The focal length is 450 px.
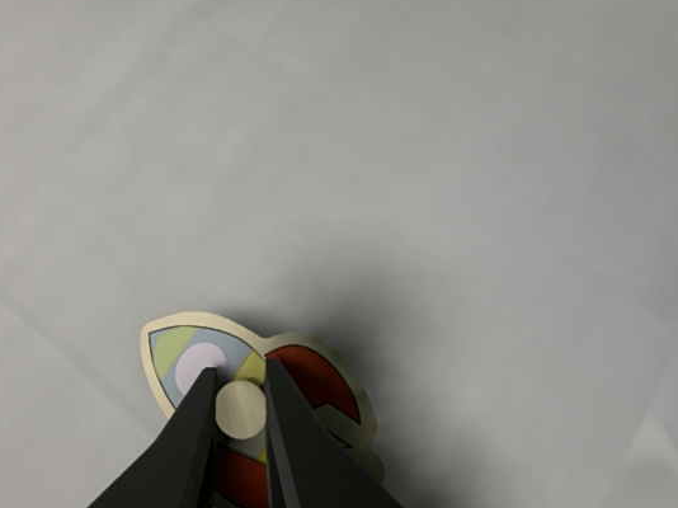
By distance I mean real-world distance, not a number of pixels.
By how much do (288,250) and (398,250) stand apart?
0.043 meters

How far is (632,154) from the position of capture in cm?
22.1

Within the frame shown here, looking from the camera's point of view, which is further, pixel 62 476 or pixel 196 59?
pixel 196 59

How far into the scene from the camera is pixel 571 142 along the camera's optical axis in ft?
0.711

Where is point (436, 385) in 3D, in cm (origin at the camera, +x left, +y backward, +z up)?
(-2.9, -18.2, -4.6)

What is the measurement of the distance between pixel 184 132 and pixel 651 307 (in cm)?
19.1

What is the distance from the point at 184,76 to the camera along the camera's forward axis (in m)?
0.186

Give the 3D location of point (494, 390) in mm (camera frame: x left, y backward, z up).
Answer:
(-49, -186, -47)

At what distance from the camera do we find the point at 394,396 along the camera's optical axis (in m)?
0.177

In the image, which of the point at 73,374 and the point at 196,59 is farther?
the point at 196,59

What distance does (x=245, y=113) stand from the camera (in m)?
0.189

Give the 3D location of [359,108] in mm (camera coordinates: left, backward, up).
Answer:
(-5, -201, 64)

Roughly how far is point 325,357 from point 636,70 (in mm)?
201

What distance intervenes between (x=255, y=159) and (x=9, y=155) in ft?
0.356

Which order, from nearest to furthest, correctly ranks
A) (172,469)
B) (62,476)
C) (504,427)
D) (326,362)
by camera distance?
(172,469) → (326,362) → (62,476) → (504,427)

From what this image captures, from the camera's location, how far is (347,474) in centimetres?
6.6

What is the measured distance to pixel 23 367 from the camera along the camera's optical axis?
0.483 feet

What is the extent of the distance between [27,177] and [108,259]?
0.175 ft

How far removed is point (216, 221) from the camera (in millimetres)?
176

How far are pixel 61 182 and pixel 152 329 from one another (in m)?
0.100

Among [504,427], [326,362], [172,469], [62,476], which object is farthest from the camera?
[504,427]

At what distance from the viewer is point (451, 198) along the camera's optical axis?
0.655 ft
